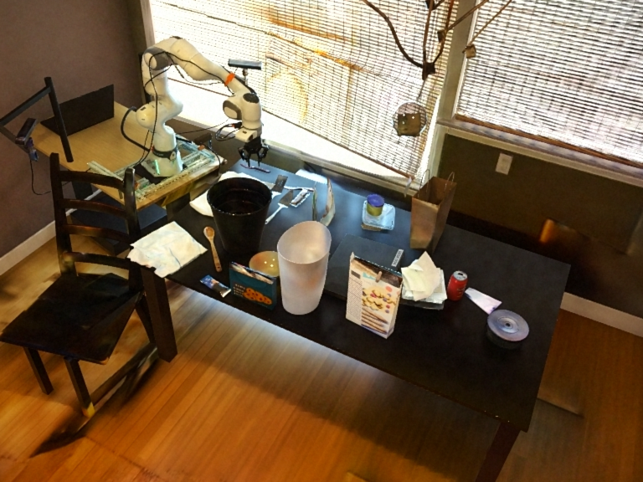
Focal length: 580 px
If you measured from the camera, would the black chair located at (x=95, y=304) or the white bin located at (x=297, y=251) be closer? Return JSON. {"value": "white bin"}
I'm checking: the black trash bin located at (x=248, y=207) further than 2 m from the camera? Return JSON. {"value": true}
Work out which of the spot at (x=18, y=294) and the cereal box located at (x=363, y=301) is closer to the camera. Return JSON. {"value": "cereal box located at (x=363, y=301)"}
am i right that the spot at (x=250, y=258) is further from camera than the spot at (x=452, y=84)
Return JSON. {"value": false}
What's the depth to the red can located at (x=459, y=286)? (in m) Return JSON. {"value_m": 2.37}
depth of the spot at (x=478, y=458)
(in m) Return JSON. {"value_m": 2.72}
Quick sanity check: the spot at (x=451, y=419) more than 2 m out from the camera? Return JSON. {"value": true}
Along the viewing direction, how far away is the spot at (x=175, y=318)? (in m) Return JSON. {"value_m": 3.28}
